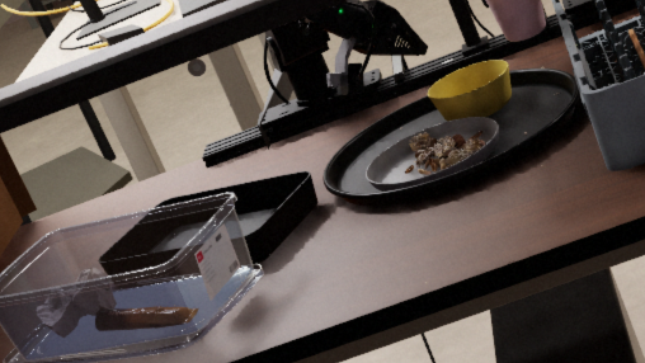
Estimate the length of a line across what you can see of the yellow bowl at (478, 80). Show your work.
True span: about 10.9 cm
Edge pixels: (433, 102), (510, 82)
Apparent span = sqrt((510 - 433)^2 + (102 - 82)^2) = 80 px
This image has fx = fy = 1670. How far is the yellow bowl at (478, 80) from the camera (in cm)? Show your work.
Distance from the camera = focal length * true span / apparent span = 1670 * 10.9 / 80 = 227.5 cm
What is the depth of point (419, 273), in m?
1.899
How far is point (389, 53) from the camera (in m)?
2.309
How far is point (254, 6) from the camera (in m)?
1.648
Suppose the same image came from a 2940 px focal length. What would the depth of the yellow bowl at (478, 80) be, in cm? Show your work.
Distance from the camera = focal length * true span / apparent span = 2940 * 10.9 / 80 = 400.6 cm
